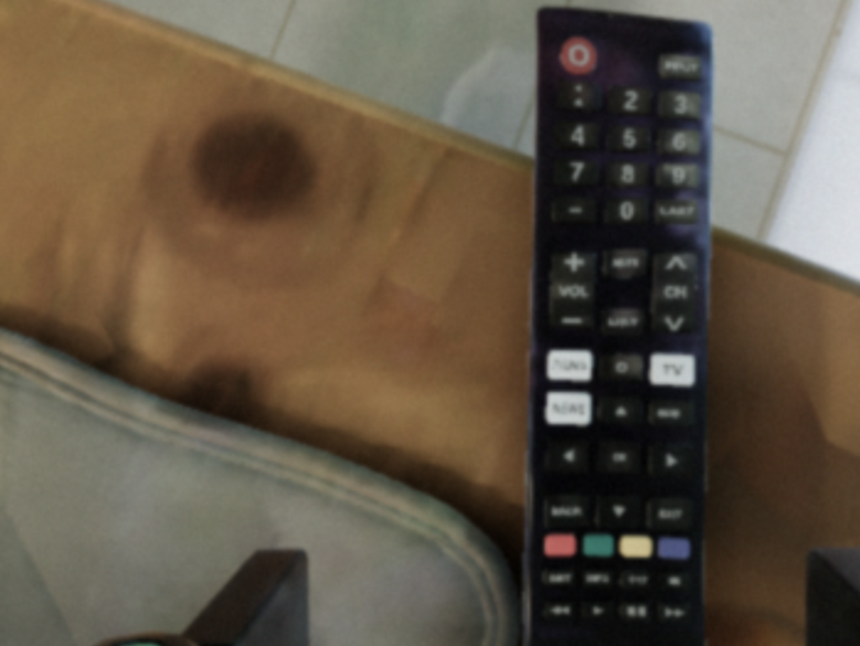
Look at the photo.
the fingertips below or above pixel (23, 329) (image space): Below
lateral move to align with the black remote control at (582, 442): Right: 10 millimeters
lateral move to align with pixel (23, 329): Left: 134 millimeters
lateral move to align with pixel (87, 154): Left: 119 millimeters
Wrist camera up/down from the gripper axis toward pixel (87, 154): Up
